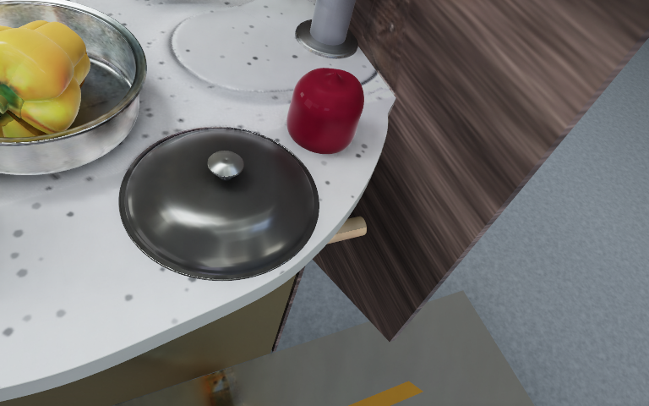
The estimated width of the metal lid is 0.093 m.
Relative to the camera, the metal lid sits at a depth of 0.212 m.
